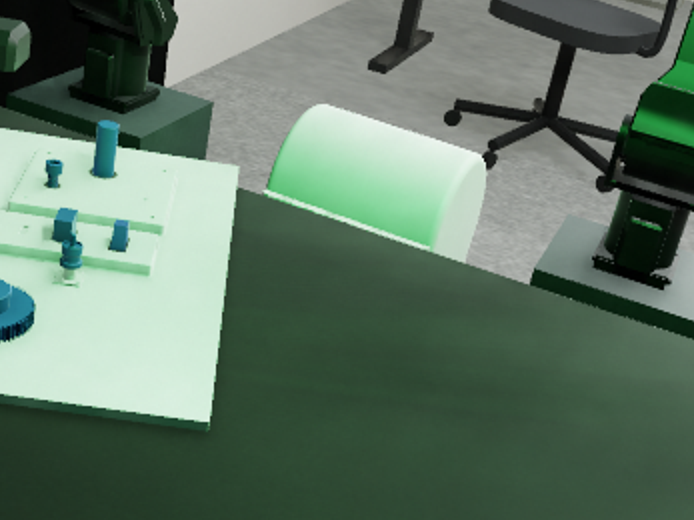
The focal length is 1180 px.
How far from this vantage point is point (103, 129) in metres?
0.878

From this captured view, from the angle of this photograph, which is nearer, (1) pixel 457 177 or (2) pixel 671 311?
(2) pixel 671 311

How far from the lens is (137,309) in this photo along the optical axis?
0.743 meters

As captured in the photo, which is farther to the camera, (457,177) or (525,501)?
(457,177)

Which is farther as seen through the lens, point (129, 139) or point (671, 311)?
point (129, 139)

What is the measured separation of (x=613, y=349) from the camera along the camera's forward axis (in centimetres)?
83.2

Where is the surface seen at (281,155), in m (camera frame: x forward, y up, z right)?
(1.119, 0.100, -0.063)

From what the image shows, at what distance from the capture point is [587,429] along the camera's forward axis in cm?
72.9

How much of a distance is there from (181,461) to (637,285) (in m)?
0.464

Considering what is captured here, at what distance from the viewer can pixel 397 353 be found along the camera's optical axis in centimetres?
76.9

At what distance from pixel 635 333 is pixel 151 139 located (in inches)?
17.99

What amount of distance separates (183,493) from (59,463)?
66 mm

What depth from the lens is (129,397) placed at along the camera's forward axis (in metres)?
0.654

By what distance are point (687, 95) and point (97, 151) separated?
44.4 cm

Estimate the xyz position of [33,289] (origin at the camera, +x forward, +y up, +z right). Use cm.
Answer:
(74.1, -1.8, -19.9)

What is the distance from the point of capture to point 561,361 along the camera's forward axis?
0.802m

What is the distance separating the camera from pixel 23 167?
0.906 m
